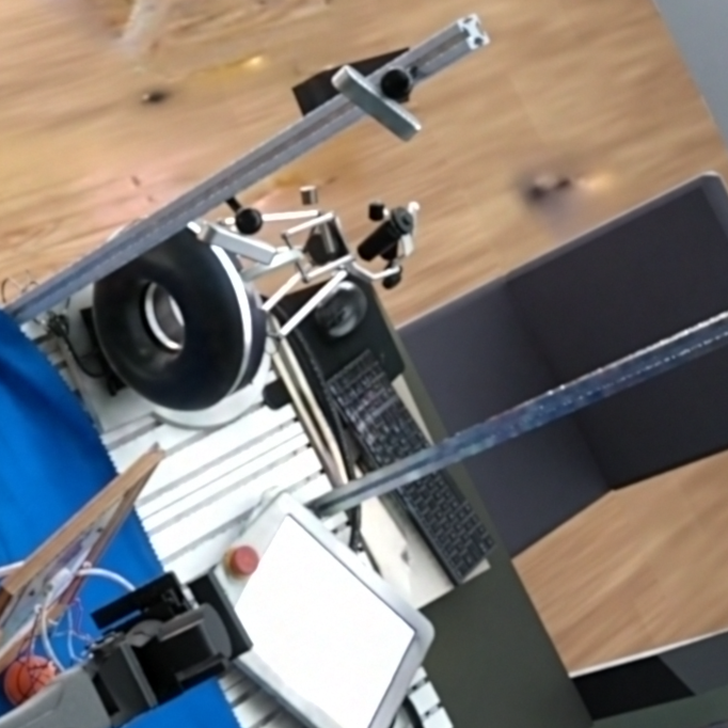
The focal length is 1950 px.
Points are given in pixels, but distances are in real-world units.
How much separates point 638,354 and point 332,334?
0.686 meters

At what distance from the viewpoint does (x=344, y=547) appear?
101.98 inches

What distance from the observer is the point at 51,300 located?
2.323 metres

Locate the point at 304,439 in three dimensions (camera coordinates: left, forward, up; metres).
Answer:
(0.081, 2.673, -0.103)

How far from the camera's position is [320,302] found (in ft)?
9.049

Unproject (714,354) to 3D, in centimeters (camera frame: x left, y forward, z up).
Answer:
(-58.2, 323.6, 1.5)

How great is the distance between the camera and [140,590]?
2.010 m

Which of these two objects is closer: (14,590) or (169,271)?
(14,590)

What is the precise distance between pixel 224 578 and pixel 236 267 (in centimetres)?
40.3

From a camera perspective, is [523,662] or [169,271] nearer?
[169,271]

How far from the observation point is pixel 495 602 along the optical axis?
9.503 feet

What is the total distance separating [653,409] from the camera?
3353 millimetres

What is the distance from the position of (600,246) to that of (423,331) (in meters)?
0.334

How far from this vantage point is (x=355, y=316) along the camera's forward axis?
2766 mm

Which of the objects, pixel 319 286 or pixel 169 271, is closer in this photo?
pixel 169 271

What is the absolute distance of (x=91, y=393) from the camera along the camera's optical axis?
2451 millimetres

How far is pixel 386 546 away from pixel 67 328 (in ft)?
1.884
